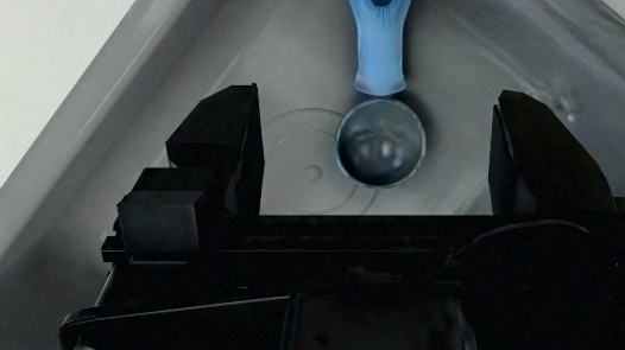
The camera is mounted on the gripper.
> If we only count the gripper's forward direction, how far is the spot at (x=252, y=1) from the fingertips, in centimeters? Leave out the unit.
11.3
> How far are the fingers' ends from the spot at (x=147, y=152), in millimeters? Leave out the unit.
158
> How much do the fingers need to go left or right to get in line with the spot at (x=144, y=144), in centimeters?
9.6 left
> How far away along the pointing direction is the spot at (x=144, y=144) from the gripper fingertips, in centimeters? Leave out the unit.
10.4
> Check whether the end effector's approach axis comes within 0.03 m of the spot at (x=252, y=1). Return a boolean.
False
